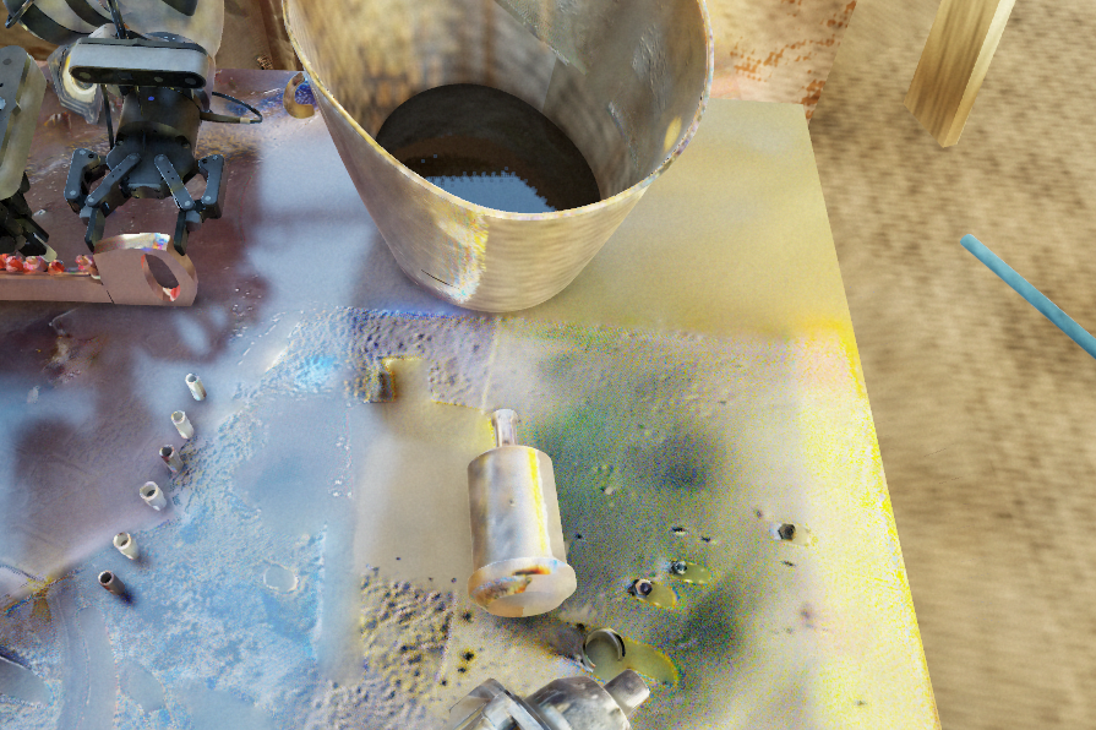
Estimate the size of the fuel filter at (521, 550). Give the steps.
Real size ≈ 13.8 cm
Edge pixels: (521, 445), (521, 617)
Apparent size = 617 - 445 = 172 px
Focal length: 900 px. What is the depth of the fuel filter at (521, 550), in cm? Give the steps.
Distance from the camera = focal length * real size / apparent size = 900 * 13.8 / 172 = 72.2 cm
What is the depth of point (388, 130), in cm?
96.6
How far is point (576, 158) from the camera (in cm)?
95.1
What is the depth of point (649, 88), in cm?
83.8
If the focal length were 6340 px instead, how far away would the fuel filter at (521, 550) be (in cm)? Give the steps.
Distance from the camera = focal length * real size / apparent size = 6340 * 13.8 / 172 = 508.7 cm
